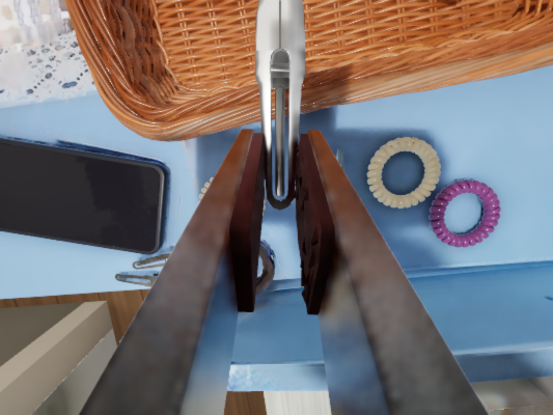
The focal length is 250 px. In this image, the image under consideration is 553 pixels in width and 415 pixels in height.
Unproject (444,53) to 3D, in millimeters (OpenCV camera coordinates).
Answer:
(82, -75, 125)

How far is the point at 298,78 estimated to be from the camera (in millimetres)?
67

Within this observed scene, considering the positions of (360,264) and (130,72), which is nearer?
(360,264)

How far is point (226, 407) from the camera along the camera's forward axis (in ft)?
3.876

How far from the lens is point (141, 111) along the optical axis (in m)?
0.130

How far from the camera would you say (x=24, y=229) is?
19.7cm

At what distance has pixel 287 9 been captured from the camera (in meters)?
0.062

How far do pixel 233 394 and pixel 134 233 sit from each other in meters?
1.294

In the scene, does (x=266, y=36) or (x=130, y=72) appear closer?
(x=266, y=36)

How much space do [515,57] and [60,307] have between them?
146.7 centimetres

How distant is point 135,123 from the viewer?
0.129m

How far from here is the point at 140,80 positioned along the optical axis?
0.488 feet

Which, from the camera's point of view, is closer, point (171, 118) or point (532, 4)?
point (171, 118)

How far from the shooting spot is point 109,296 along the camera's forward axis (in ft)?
3.488

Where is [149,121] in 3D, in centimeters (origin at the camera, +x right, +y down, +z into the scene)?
(-6.7, -4.5, 13.1)

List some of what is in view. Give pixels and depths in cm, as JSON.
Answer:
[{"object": "black phone", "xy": [80, 187], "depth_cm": 19.1}, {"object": "metallic hair clip", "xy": [285, 34], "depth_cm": 6.3}, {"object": "cream ring", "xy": [435, 167], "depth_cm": 19.1}, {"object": "purple coil ring", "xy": [489, 201], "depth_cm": 19.7}]

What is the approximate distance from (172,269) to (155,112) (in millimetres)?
127

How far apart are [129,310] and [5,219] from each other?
107.5 centimetres
